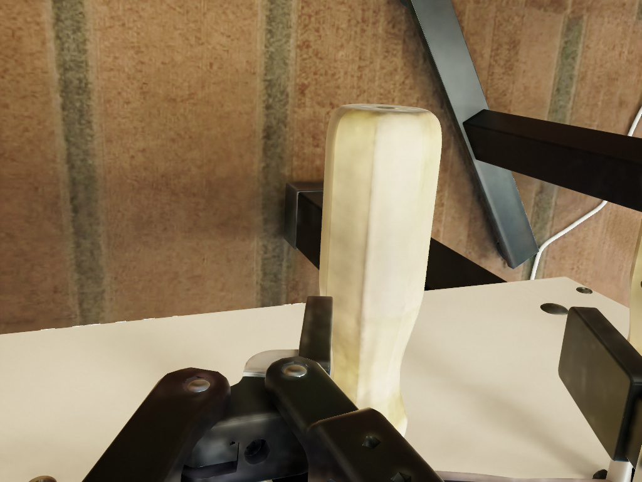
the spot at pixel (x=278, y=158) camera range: 1.03m
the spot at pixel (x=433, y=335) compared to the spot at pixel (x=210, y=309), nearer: The spot at pixel (x=433, y=335)
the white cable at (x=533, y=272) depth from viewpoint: 1.31m
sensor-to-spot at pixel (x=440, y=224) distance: 1.19m
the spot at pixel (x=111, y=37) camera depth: 0.88m
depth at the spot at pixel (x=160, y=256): 1.01m
